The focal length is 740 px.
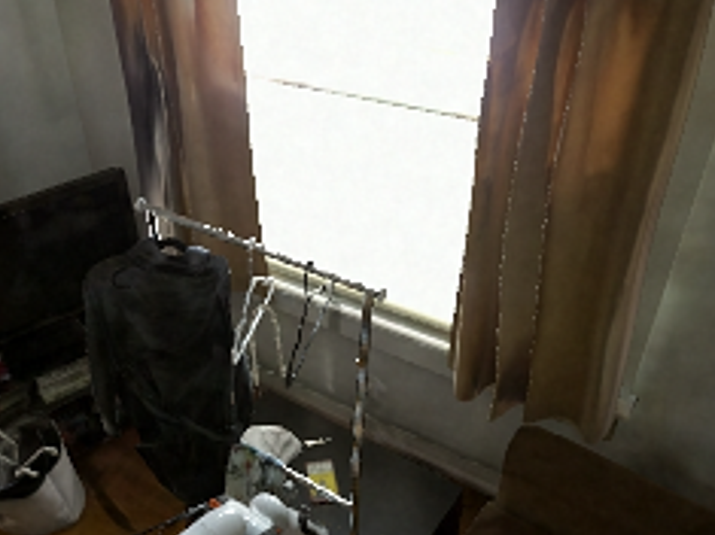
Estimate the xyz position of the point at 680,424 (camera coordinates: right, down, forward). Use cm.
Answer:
(107.6, 53.3, 259.2)

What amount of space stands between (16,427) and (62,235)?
33.11 inches

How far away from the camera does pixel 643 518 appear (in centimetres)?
230.8

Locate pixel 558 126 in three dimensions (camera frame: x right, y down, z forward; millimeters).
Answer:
(525, -370, 2084)

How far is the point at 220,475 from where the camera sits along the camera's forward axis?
2.374m

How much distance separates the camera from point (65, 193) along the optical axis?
2.928m

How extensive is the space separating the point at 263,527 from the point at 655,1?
155.1 cm

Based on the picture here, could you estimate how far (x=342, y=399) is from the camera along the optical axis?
11.391ft

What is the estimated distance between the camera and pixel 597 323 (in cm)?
231.5

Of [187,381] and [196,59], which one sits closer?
[187,381]

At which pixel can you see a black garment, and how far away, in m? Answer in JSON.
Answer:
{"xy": [174, 302], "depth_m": 2.094}

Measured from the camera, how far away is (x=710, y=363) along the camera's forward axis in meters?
2.432

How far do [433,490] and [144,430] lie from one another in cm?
108.8

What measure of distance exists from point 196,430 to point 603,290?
4.236ft

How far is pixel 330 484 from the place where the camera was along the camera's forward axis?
8.733 feet

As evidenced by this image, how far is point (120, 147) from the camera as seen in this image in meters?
3.436

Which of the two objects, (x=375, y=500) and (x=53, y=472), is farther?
(x=53, y=472)
